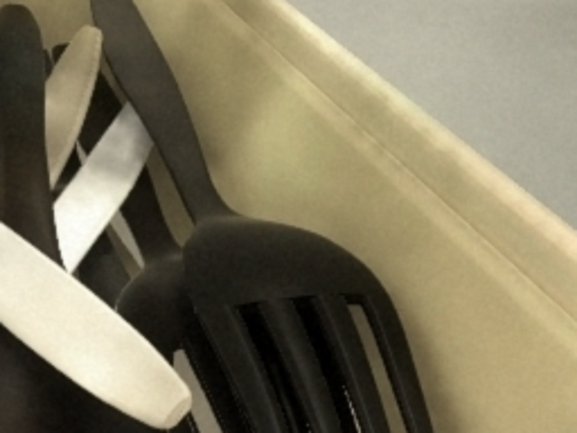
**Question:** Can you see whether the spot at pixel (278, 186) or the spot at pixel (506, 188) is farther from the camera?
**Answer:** The spot at pixel (278, 186).

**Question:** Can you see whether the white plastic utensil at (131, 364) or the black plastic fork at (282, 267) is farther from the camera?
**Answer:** The black plastic fork.

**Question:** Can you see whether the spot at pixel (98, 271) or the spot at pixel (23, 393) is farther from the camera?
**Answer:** The spot at pixel (98, 271).

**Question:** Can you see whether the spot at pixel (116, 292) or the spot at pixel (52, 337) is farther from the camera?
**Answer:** The spot at pixel (116, 292).

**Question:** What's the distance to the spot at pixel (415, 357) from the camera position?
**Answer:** 122 millimetres.

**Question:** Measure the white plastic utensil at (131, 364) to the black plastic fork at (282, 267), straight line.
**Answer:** 29 millimetres.

